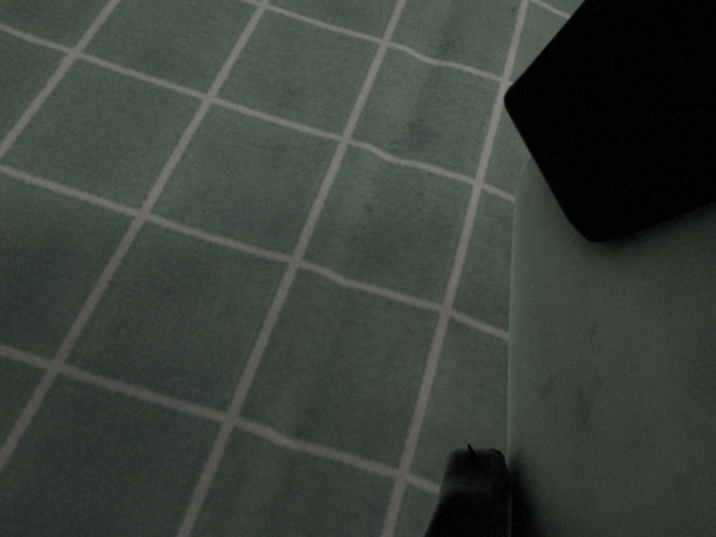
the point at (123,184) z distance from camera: 24.9 centimeters
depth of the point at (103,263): 23.3 centimeters
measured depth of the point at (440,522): 9.5 centimeters
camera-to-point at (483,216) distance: 26.5 centimeters
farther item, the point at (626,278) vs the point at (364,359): the point at (364,359)
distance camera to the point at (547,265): 11.2 centimeters
